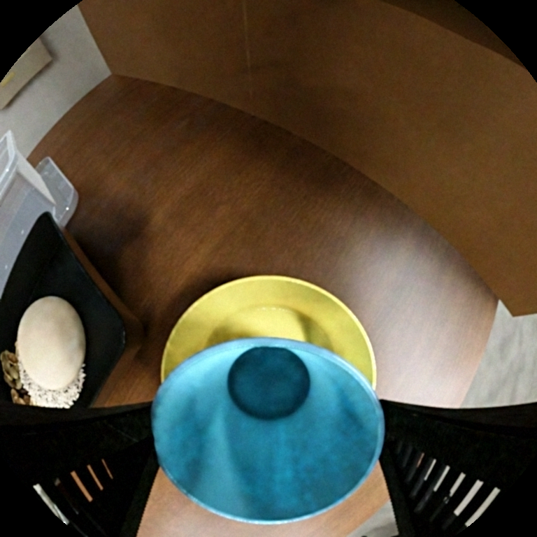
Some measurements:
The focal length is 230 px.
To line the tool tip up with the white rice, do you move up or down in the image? Down
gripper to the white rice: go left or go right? Left
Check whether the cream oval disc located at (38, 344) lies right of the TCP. No
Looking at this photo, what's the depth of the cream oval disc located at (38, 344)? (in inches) 4.8 in
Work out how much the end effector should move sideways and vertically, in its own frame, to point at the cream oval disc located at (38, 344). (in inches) 8.3 in left / 0.5 in down
